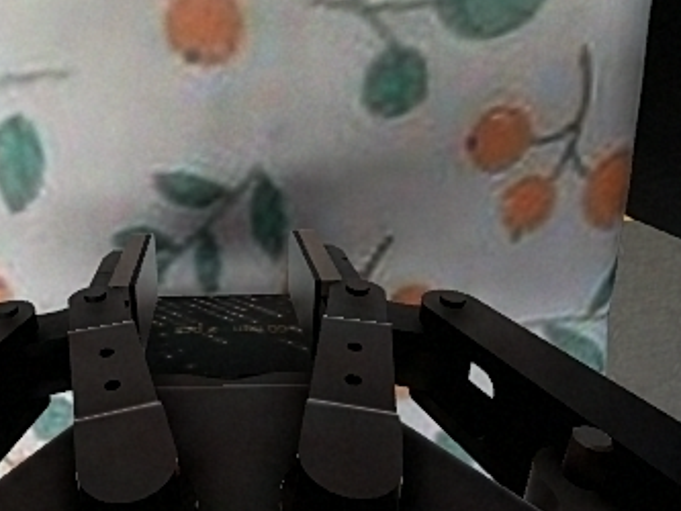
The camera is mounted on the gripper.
**Is the spot at column 91, row 413 more distant from the camera than 1 inch? Answer yes or no.**
Yes

**Find the distance between the spot at column 514, row 503 and the camera. No need to be exact.**
3 inches

**Does the spot at column 639, row 301 sit beyond the 80 inches mark from the camera? Answer yes or no.**
No

**I want to know how far the spot at column 657, row 113 is from the camera. No need to be exact.**
15 inches

**Tell me how far into the scene the spot at column 497, row 223 sits, measured from the camera. No need to be exact.**
8 inches

